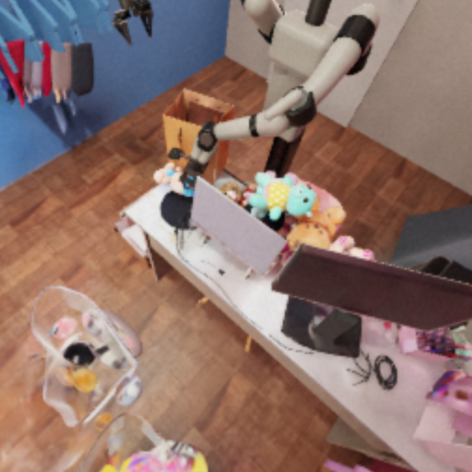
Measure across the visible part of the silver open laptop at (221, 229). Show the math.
Real size ≈ 32.8 cm
Endpoints: (193, 208), (273, 267)
Size in the image = √((273 − 193)² + (267 − 208)²) = 99 px
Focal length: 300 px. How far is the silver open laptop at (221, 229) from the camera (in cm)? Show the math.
Depth = focal length × real size ÷ size in the image = 300 × 32.8 ÷ 99 = 99.4 cm
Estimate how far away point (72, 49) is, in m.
1.695
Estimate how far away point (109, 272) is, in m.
1.878
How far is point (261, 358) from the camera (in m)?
1.677
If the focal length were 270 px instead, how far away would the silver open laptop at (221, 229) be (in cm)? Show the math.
Depth = focal length × real size ÷ size in the image = 270 × 32.8 ÷ 99 = 89.5 cm
